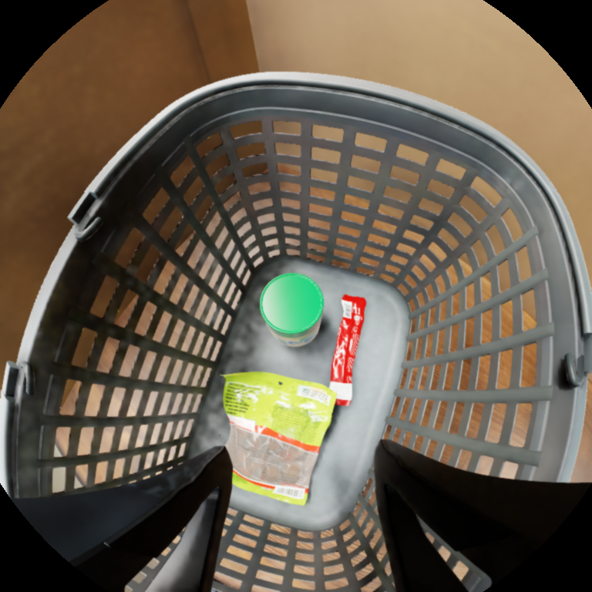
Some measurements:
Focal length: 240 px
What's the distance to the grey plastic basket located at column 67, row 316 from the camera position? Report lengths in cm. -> about 9.1 cm
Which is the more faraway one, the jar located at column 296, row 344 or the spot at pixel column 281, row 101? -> the jar located at column 296, row 344
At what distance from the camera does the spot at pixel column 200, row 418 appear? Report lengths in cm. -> about 27.3 cm
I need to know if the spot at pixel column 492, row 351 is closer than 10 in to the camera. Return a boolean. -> true
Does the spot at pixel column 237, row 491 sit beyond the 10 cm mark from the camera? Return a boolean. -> true
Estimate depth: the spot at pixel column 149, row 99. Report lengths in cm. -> about 19.6 cm
